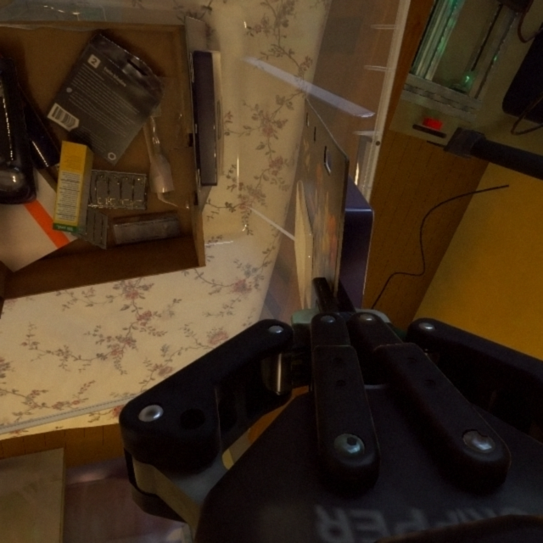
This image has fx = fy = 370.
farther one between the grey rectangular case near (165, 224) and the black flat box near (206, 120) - The grey rectangular case.
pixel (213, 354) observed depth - 107 millimeters.
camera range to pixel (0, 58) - 371 millimeters.
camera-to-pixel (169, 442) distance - 80 millimeters.
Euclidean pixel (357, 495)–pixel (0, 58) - 486 millimeters.
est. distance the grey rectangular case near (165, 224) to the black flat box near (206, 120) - 185 millimeters.
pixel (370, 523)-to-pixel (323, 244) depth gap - 107 millimeters.
